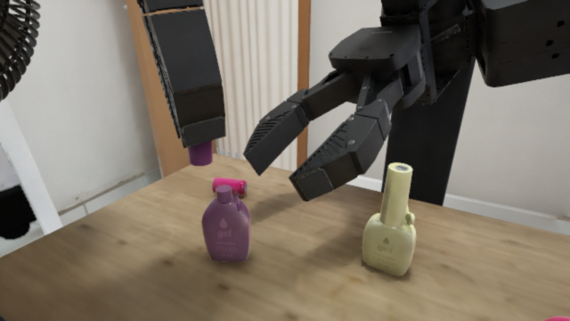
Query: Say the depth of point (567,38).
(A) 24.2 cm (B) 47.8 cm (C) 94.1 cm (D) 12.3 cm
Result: (A) 24.2 cm
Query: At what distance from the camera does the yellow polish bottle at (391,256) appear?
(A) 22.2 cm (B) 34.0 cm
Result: (A) 22.2 cm
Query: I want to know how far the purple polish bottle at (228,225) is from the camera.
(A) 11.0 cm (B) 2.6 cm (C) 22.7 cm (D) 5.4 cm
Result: (C) 22.7 cm
